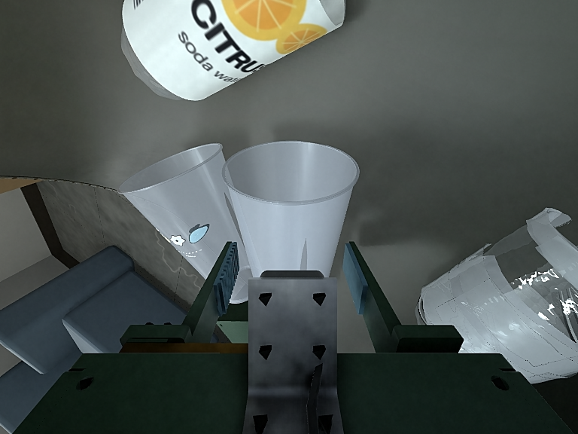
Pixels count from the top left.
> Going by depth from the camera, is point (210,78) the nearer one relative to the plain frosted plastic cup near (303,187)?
yes
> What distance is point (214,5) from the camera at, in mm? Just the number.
99
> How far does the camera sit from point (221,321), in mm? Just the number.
803
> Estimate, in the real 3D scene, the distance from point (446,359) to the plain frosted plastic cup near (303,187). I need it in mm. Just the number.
139
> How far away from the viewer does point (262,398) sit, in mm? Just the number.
70
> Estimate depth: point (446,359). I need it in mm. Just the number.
84
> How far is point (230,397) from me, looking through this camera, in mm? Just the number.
73
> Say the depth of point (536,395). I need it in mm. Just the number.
73
